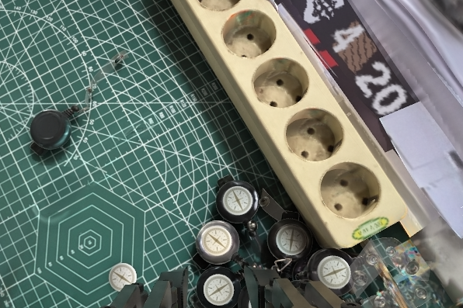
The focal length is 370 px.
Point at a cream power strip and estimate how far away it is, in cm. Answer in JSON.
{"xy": [335, 167], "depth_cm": 25.7}
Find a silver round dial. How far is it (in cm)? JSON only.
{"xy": [217, 237], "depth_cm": 26.8}
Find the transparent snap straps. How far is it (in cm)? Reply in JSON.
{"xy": [371, 253], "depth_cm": 23.2}
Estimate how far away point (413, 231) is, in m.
0.261
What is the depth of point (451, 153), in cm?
24.8
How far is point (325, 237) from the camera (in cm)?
25.4
